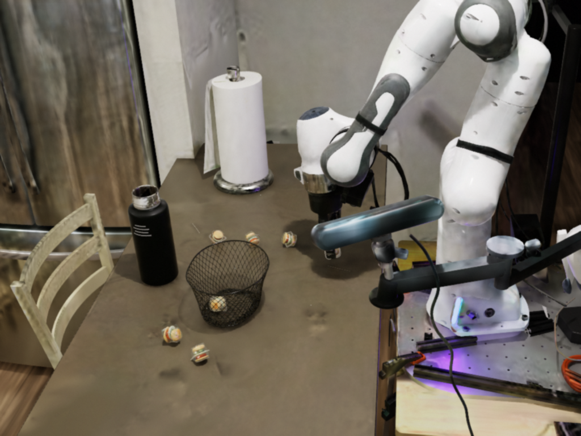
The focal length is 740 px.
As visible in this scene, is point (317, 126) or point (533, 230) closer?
point (317, 126)

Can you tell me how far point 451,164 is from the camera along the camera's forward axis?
1.43m

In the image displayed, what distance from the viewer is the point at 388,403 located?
1.57m

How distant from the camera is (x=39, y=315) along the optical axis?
1.73 m

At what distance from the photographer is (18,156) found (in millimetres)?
2235

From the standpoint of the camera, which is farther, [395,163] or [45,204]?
[45,204]

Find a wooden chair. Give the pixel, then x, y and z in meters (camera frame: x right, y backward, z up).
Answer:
(44, 336), at (-0.587, -1.762, -0.284)

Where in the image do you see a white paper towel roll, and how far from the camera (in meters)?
(234, 113), 1.959 meters

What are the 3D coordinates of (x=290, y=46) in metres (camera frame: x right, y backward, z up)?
(-0.001, -2.769, 0.644)

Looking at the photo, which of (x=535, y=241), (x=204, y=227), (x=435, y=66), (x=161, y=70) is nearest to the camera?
(x=535, y=241)

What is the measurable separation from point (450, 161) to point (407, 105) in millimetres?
1387

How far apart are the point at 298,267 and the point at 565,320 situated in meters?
0.61

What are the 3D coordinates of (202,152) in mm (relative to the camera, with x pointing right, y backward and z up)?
(-275, -2313, 204)

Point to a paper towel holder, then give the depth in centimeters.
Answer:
[261, 187], 207.6 centimeters

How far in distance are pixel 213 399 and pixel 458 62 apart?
1.77 meters

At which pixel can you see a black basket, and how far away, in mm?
[257, 298], 1646 mm

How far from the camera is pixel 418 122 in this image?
9.349 ft

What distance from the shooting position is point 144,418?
136.0 centimetres

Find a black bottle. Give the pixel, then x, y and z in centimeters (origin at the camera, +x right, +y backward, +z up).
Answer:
(144, 204), at (-31.9, -161.2, 3.0)

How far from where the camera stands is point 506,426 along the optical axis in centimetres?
142.2

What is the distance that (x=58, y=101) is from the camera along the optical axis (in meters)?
2.17

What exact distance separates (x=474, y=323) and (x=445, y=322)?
60 mm
